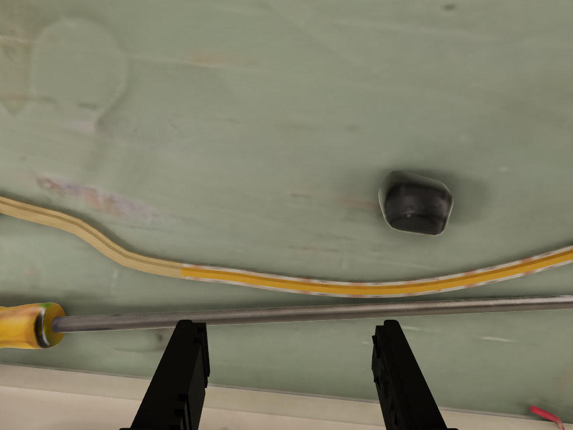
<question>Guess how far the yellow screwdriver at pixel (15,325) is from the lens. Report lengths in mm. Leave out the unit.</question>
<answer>211</answer>
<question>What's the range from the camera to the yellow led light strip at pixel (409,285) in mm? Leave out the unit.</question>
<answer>207</answer>
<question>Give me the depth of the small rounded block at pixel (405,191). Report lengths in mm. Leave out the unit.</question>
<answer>177</answer>
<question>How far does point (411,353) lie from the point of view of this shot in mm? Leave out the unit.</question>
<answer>109</answer>
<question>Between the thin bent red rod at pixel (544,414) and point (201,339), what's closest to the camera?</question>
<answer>point (201,339)</answer>
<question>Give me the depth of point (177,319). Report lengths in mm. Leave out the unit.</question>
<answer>213</answer>
